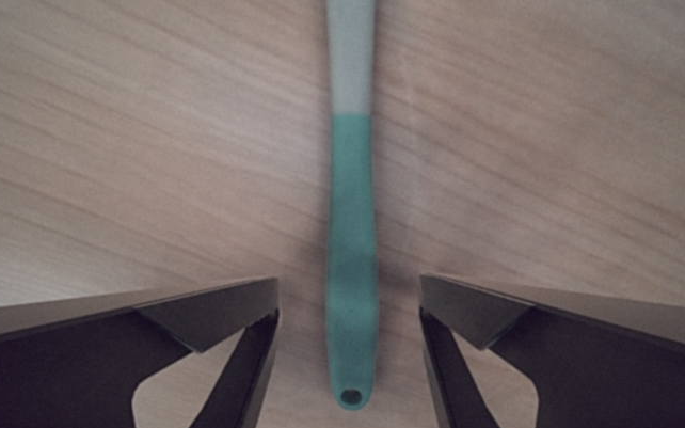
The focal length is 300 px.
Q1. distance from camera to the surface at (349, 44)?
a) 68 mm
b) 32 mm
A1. a) 68 mm

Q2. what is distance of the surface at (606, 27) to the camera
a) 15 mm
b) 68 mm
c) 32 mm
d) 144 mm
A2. b) 68 mm

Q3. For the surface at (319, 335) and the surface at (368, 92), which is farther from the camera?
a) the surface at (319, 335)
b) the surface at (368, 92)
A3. a) the surface at (319, 335)

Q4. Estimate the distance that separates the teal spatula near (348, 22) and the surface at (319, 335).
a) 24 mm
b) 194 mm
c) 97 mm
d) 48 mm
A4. c) 97 mm

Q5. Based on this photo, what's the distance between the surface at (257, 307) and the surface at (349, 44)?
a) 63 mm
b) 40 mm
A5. a) 63 mm

